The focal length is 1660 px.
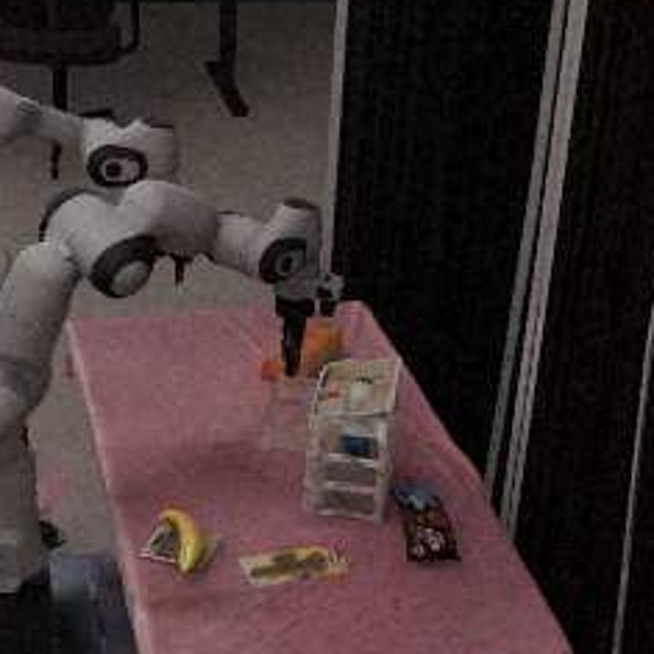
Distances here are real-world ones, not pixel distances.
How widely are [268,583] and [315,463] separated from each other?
26.6cm

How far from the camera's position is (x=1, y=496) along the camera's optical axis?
2.82m

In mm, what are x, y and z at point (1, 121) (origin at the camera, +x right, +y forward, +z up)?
(-591, 3050, 373)

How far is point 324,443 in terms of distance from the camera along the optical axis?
306.1 cm

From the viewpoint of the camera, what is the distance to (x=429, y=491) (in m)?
3.16

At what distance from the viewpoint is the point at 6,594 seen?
2894 mm

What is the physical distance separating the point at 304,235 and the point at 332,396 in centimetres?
32.1

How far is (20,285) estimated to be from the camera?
2632 millimetres

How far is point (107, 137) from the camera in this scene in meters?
3.15

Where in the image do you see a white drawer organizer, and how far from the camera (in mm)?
(346, 491), 3100 mm

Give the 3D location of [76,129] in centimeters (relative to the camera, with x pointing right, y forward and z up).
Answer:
(-48.1, 322.2, 37.9)

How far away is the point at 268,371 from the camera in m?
3.58

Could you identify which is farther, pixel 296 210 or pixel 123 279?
pixel 296 210

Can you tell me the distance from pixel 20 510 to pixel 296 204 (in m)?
0.73

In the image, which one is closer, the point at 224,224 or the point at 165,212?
the point at 165,212

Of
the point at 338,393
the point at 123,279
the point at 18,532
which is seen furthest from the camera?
the point at 338,393

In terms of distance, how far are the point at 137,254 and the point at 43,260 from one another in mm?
148

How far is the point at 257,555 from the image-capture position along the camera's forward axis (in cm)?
300.3
